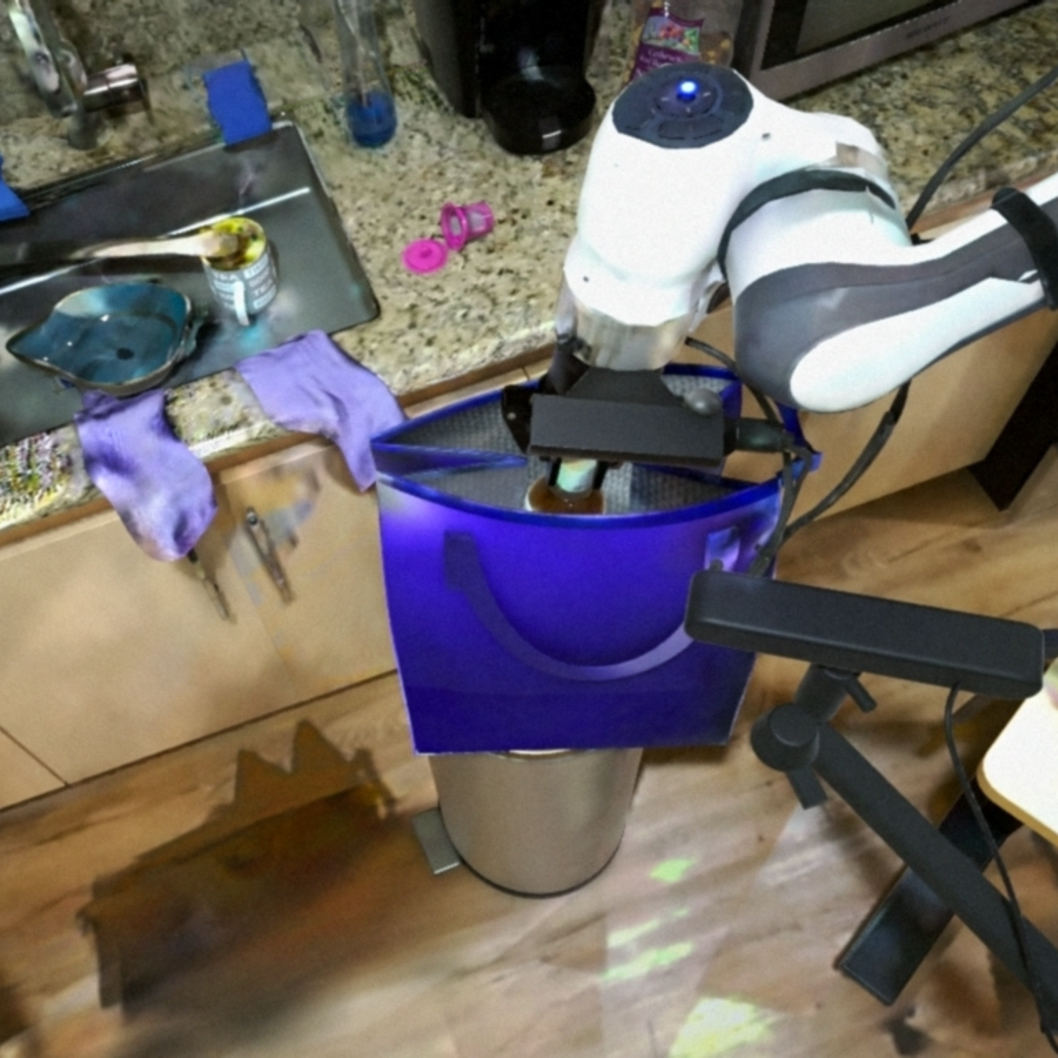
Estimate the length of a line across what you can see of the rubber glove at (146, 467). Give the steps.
Real span ≈ 9.7 cm
Edge pixels: (102, 491), (185, 446)
Span in pixels = √((185 - 102)² + (491 - 446)²) = 94 px
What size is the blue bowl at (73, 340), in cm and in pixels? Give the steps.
Real span ≈ 17.4 cm
Edge pixels: (42, 319), (180, 349)
Span in pixels = √((180 - 42)² + (349 - 319)²) = 141 px
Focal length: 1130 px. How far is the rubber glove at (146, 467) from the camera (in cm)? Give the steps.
Depth = focal length × real span / span in pixels = 1130 × 9.7 / 94 = 116.6 cm
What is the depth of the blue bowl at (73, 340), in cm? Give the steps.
Depth = focal length × real span / span in pixels = 1130 × 17.4 / 141 = 139.4 cm
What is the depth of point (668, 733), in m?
1.123
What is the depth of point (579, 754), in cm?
118.5
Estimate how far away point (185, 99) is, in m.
1.446
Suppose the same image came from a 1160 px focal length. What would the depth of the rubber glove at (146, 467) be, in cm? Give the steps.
Depth = focal length × real span / span in pixels = 1160 × 9.7 / 94 = 119.7 cm
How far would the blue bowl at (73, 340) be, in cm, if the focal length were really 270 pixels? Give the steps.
Depth = focal length × real span / span in pixels = 270 × 17.4 / 141 = 33.3 cm
